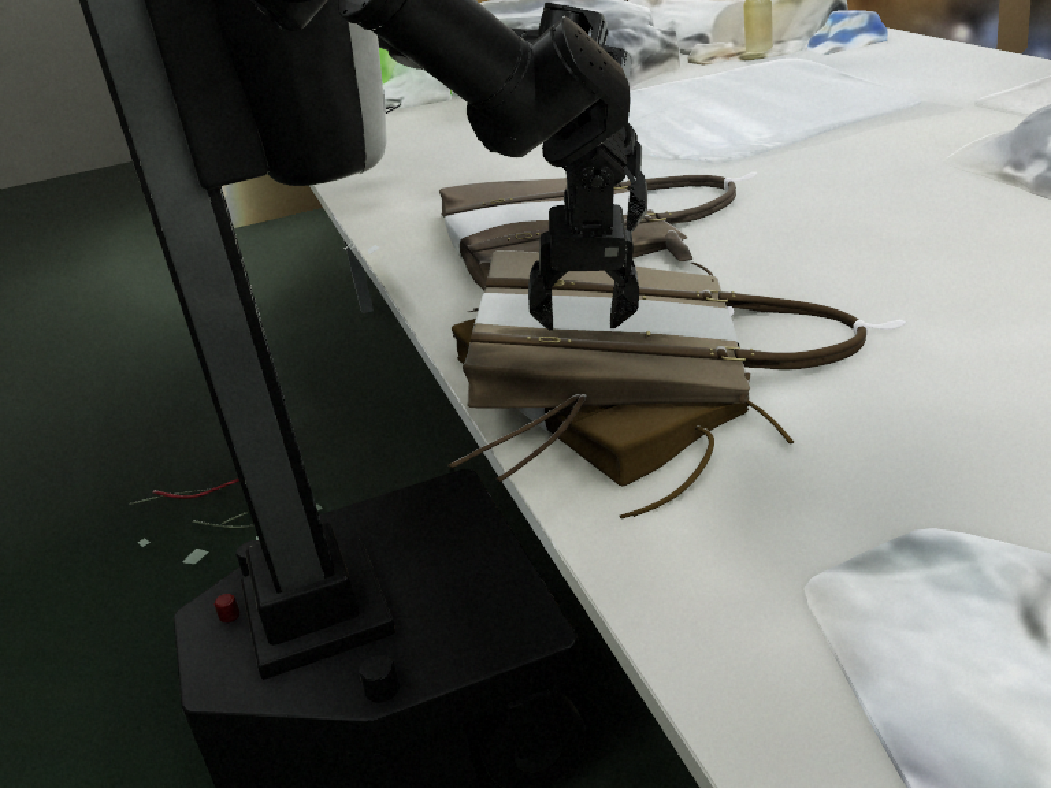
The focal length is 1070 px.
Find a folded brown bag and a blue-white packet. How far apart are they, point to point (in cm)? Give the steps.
Folded brown bag: at (698, 364), depth ≈ 131.7 cm
Blue-white packet: at (849, 25), depth ≈ 283.9 cm
Gap across the image ≈ 114.2 cm
Depth gap = 283.9 - 131.7 = 152.2 cm
Straight-line distance = √(gap across the image² + depth gap²) = √(114.2² + 152.2²) = 190.3 cm
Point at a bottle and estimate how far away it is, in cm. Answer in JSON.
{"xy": [761, 41], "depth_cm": 284.1}
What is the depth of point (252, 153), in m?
1.36
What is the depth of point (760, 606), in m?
1.00
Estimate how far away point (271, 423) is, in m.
1.54
